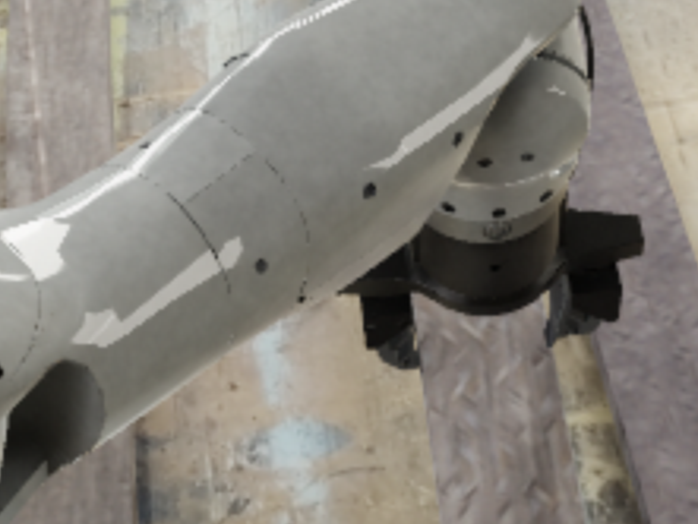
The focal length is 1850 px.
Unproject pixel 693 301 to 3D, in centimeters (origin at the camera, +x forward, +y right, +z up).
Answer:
(110.0, 19.9, -2.4)

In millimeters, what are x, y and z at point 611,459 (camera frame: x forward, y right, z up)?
(1054, 147, -111)

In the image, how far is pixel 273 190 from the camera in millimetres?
646

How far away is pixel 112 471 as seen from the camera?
1.049 m

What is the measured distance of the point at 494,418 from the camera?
956 millimetres

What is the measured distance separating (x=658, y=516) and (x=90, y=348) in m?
0.490

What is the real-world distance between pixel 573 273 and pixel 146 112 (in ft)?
1.462

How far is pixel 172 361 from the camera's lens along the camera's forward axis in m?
0.625

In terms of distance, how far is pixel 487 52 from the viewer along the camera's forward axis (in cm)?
70.1

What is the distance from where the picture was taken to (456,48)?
696 mm

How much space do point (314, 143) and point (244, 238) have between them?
0.144 feet

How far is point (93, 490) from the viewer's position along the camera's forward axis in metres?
1.041

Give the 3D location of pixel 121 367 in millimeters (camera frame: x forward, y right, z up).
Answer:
(606, -75, -35)

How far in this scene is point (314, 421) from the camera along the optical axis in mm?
1086

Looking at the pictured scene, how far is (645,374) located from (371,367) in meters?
0.160

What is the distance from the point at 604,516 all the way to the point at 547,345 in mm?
112

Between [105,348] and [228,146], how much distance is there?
3.60 inches

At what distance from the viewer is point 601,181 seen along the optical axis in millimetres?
1169
